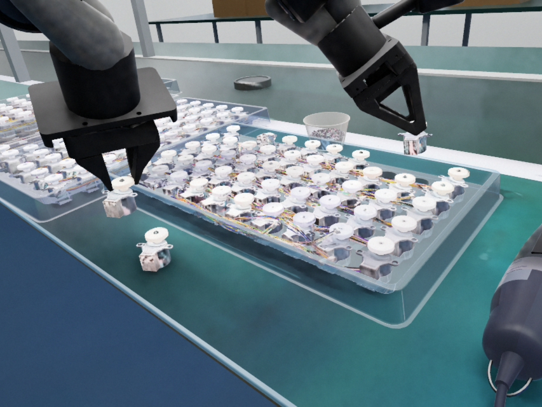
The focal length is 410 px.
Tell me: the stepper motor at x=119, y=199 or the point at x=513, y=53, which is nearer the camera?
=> The stepper motor at x=119, y=199.
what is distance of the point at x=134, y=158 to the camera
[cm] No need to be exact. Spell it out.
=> Thirty-seven centimetres.
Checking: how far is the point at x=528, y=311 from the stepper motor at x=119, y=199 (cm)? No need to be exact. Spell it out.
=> Thirty-four centimetres.
